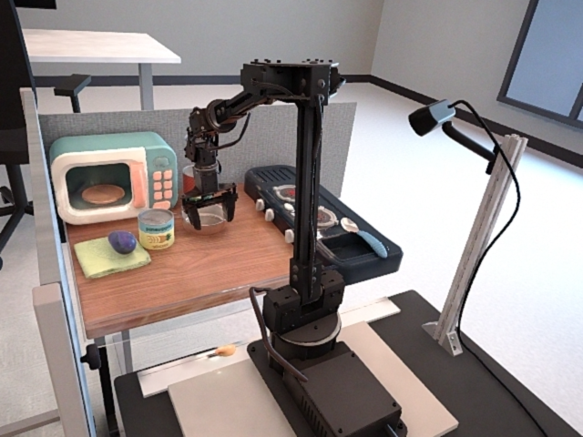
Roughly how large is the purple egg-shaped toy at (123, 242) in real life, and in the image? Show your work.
True size ≈ 4.8 cm
Opposite edges: (109, 242), (136, 242)
Apparent size = 136 − 109 = 27 px
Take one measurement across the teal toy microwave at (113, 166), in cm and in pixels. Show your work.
True size ≈ 17.8 cm
Opposite edges: (111, 133), (117, 220)
Apparent size = √((117 − 111)² + (220 − 133)²) = 87 px
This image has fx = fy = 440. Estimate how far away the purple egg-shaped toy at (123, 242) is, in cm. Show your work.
Distance from the camera = focal length × true size ÷ apparent size = 440 × 4.8 ÷ 27 = 78.2 cm
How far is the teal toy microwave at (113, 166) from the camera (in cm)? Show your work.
Distance from the camera = focal length × true size ÷ apparent size = 440 × 17.8 ÷ 87 = 90.0 cm
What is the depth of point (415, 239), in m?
2.319
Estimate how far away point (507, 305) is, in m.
1.908
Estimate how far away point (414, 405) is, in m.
0.578
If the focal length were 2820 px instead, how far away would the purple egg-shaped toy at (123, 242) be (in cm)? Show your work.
Distance from the camera = focal length × true size ÷ apparent size = 2820 × 4.8 ÷ 27 = 501.3 cm
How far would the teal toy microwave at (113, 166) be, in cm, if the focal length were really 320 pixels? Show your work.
Distance from the camera = focal length × true size ÷ apparent size = 320 × 17.8 ÷ 87 = 65.5 cm
